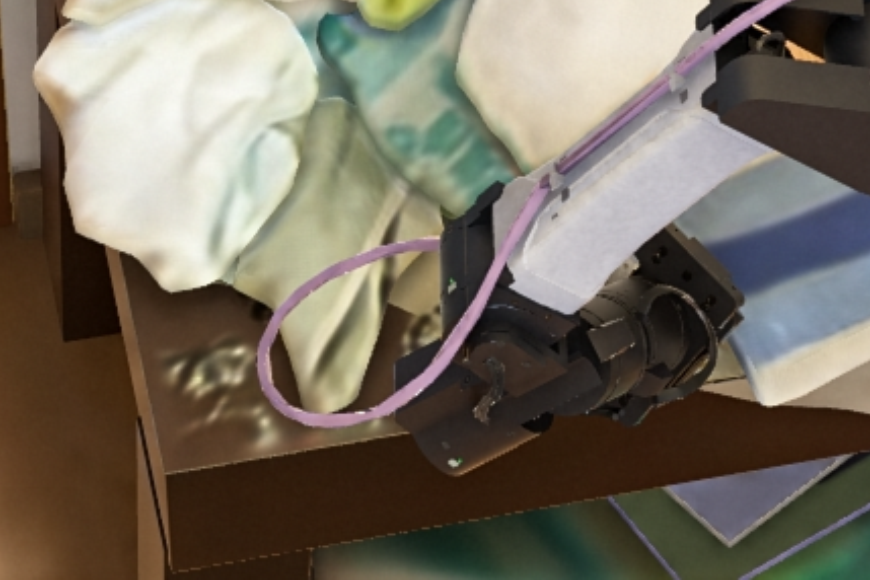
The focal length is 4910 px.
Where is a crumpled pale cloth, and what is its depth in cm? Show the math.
Pixel: (232, 86)
Edge pixels: (64, 173), (314, 102)
Size in pixels = sqrt((314 - 64)^2 + (173 - 102)^2) = 260 px
Actual size: about 14.9 cm
Distance from the camera = focal length * actual size / size in pixels = 4910 * 14.9 / 260 = 281.4 cm
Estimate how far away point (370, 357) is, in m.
2.791
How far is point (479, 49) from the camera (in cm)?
282.1
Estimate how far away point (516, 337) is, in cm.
254.5
